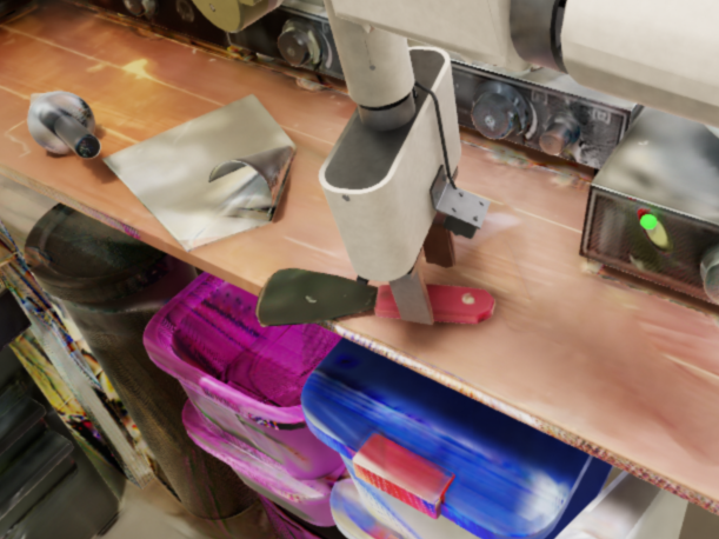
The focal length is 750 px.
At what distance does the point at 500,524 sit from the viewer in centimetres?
66.0

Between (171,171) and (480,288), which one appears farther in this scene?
(171,171)

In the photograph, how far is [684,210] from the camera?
1.793 feet

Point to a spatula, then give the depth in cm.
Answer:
[314, 298], 65.3 cm

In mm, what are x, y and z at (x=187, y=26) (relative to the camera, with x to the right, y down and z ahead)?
(-209, -298, 959)

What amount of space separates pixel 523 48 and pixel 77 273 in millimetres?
972

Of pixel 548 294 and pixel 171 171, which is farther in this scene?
pixel 171 171

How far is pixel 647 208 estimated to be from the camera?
1.835ft

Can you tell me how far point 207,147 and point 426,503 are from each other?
0.437m

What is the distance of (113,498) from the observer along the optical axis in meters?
1.624

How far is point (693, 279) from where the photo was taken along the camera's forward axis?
575 millimetres

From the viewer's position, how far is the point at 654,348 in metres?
0.582

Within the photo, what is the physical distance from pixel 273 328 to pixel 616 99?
2.306 feet

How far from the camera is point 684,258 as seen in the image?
22.35 inches

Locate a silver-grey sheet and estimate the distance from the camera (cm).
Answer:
[222,186], 77.9 cm

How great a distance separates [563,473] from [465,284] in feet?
0.680

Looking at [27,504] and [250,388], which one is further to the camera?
[27,504]

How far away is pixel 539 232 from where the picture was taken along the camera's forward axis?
691 mm

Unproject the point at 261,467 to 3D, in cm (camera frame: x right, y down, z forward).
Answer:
(-13.6, 27.8, 105.8)
